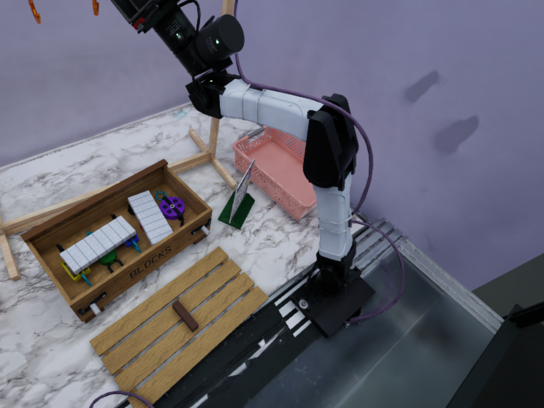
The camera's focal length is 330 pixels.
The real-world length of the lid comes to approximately 14 inches.
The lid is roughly 7 inches across.
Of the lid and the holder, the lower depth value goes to the lid.
